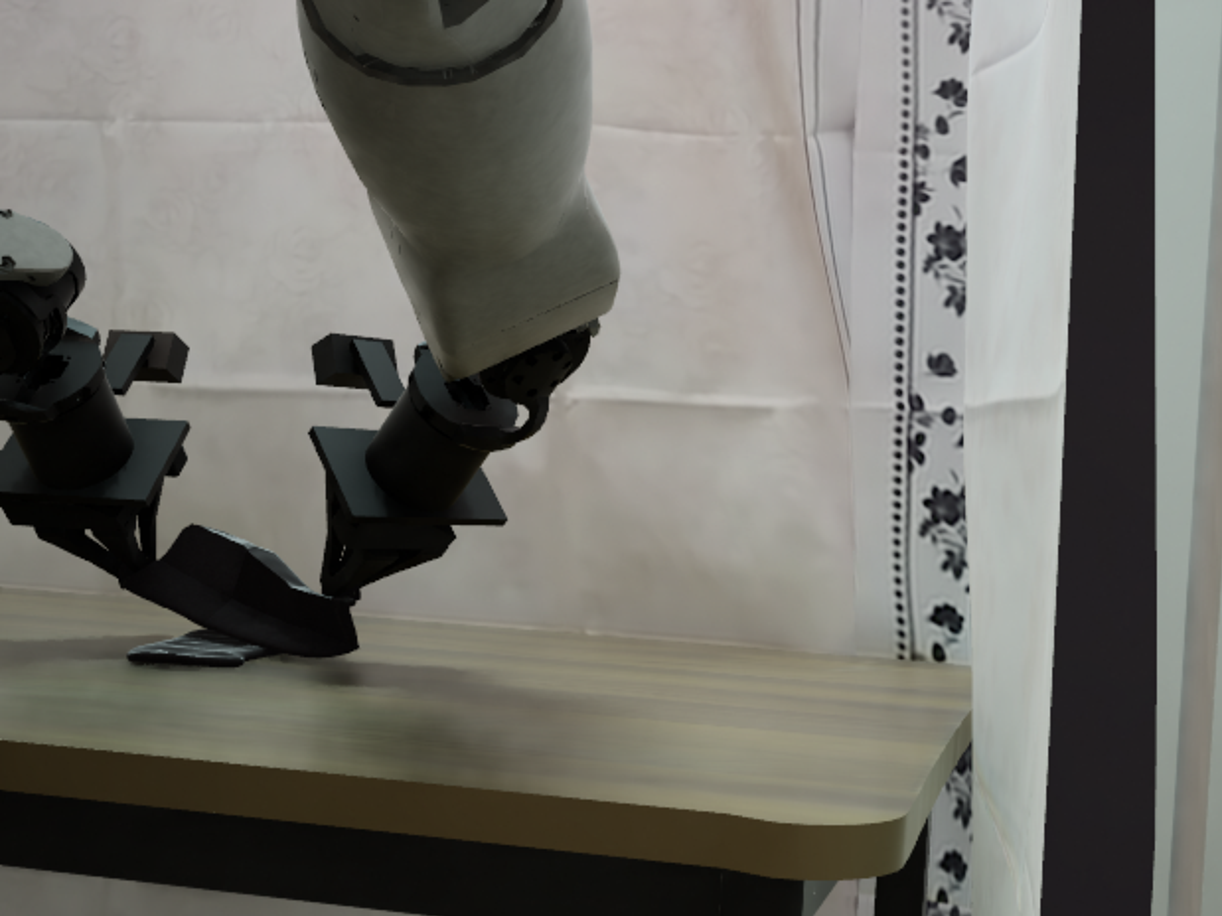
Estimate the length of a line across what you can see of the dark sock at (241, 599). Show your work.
Physical size ≈ 5.8 cm
Edges: (228, 635), (262, 548)
Size in pixels = sqrt((262 - 228)^2 + (635 - 548)^2) = 93 px
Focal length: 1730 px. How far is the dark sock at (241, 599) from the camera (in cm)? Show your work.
Depth = focal length * physical size / size in pixels = 1730 * 5.8 / 93 = 107.9 cm
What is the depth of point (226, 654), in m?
0.958
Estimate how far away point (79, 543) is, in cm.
100.4
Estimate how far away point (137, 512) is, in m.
0.999
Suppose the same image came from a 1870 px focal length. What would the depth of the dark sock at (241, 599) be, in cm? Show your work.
Depth = focal length * physical size / size in pixels = 1870 * 5.8 / 93 = 116.6 cm
